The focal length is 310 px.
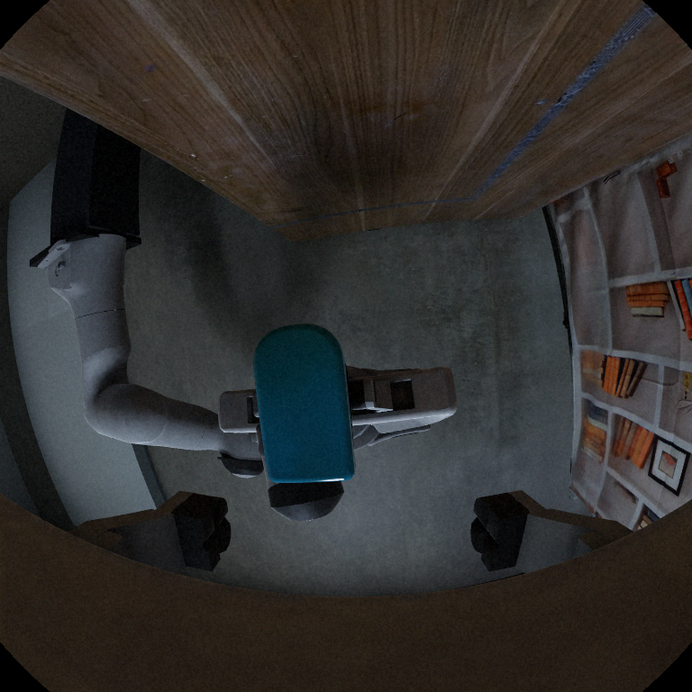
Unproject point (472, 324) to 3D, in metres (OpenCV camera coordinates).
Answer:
(0.388, -0.065, 0.908)

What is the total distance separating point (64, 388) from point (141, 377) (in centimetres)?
58.9

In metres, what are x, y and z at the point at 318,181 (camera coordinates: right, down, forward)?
(-0.045, -0.270, 0.467)

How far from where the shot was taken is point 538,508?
0.210 feet

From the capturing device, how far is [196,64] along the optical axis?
0.153m

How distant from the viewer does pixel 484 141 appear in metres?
0.347

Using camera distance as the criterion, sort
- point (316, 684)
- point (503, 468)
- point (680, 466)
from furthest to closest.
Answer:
1. point (503, 468)
2. point (680, 466)
3. point (316, 684)

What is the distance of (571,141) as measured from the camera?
0.312 m

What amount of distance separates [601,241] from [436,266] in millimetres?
484

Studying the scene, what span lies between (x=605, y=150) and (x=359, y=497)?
3.889 ft

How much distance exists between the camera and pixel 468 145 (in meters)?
0.364

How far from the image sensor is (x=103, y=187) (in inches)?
15.66

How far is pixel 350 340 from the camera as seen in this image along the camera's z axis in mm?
950

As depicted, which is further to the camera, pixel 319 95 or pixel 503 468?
pixel 503 468

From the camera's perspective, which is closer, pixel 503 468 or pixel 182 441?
pixel 182 441

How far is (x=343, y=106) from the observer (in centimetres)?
26.0

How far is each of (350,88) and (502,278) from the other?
80.7 cm
